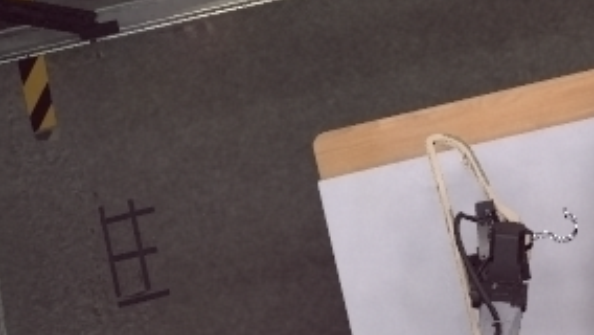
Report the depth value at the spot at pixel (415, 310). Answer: 14.6ft
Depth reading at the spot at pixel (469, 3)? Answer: 17.7ft
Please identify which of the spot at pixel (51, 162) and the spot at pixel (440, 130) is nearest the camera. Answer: the spot at pixel (440, 130)
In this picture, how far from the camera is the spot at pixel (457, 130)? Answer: 15.1ft
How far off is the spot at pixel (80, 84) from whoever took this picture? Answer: 17.7ft
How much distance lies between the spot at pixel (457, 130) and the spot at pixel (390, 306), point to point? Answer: 1.2ft
